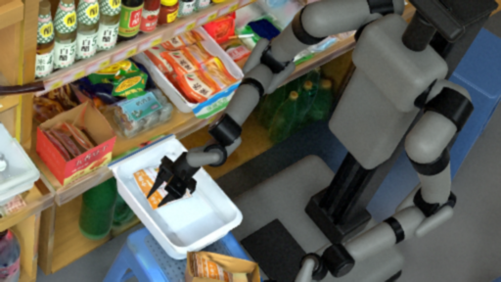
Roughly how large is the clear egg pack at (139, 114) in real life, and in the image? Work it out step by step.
Actual span ≈ 15.1 cm
Opposite edges: (118, 124), (167, 101)
Apparent span = √((167 - 118)² + (124 - 101)²) = 54 px
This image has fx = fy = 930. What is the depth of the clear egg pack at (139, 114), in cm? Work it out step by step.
Distance = focal length × actual span / apparent span = 930 × 15.1 / 54 = 260.1 cm
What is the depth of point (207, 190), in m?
2.52
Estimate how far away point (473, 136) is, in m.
3.12
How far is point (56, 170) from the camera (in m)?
2.42
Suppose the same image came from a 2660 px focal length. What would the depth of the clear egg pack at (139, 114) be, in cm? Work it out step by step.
Distance = focal length × actual span / apparent span = 2660 × 15.1 / 54 = 743.8 cm
